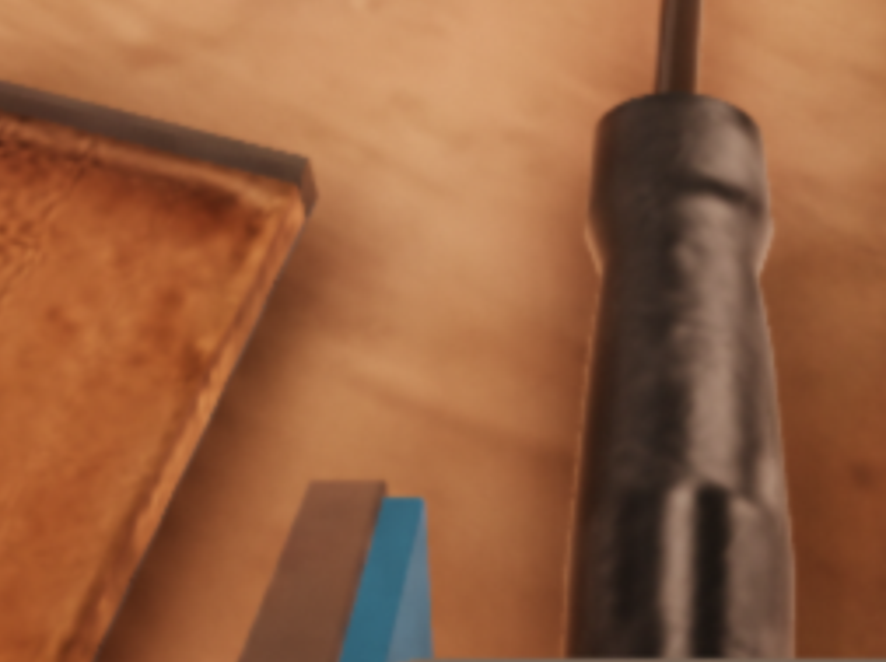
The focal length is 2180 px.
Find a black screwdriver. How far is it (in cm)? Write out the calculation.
Location: (663, 306)
Opposite edges: (585, 222), (773, 222)
Size in the image = 773 - 585 = 188 px
Physical size ≈ 1.8 cm
Depth = focal length × physical size / size in the image = 2180 × 1.8 / 188 = 20.9 cm
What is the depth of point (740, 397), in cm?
18.9
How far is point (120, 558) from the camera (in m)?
0.184
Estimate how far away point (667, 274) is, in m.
0.195
